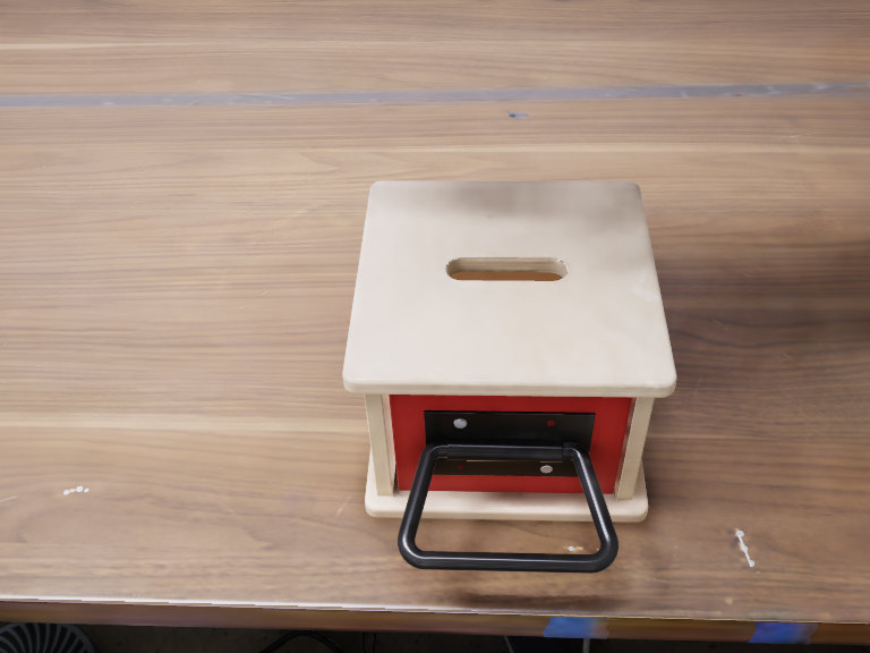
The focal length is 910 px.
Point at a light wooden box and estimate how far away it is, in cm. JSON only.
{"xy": [617, 316], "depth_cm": 42.8}
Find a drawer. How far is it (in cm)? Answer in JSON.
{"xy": [531, 431], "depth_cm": 44.0}
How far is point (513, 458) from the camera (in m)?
0.442
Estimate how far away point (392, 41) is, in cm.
84.7
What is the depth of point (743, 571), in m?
0.456
